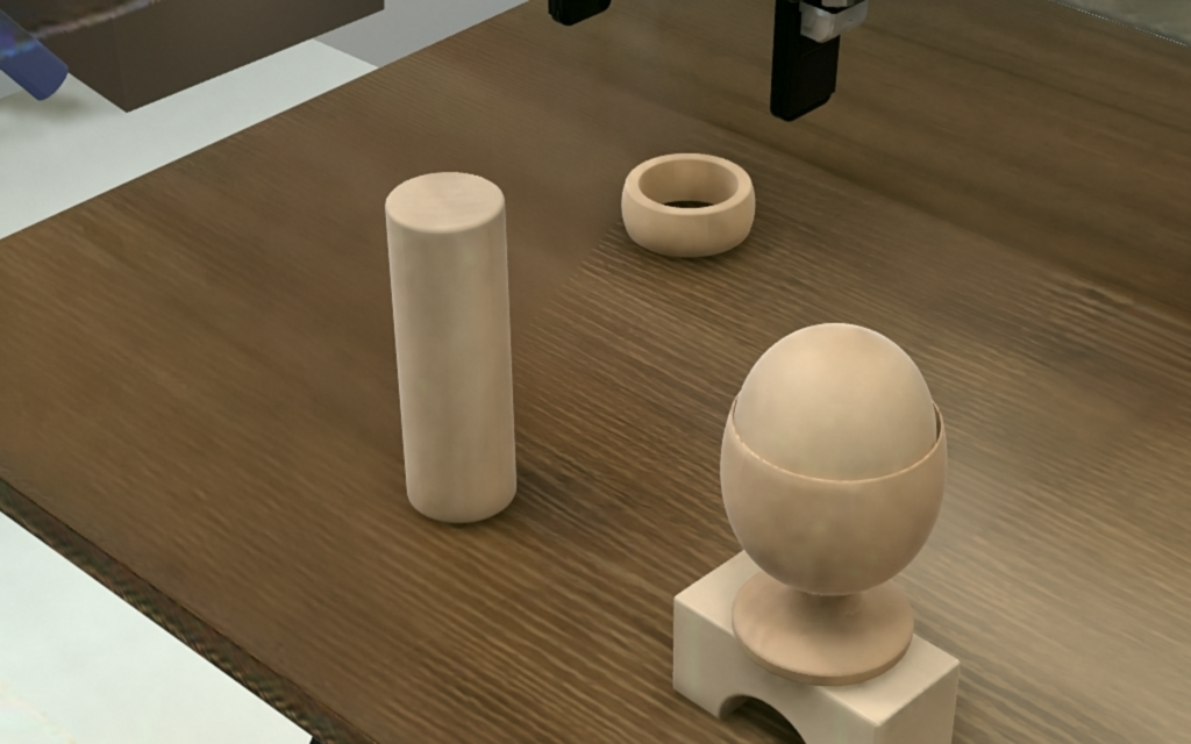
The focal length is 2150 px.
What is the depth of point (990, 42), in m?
0.802
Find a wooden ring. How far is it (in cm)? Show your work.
Position in the image: (701, 233)
Edge pixels: (621, 205), (754, 205)
Apparent size = 754 − 621 = 133 px
Physical size ≈ 4.2 cm
Depth = focal length × physical size / apparent size = 2150 × 4.2 / 133 = 67.9 cm
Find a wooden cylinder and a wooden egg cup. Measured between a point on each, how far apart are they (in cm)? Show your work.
Wooden cylinder: at (458, 310), depth ≈ 52.9 cm
Wooden egg cup: at (811, 560), depth ≈ 44.7 cm
Offset in the image plane ≈ 9.5 cm
Depth offset = 52.9 − 44.7 = 8.2 cm
Distance = √(offset in the image plane² + depth offset²) = √(9.5² + 8.2²) = 12.5 cm
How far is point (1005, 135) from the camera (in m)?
0.742
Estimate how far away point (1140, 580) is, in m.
0.545
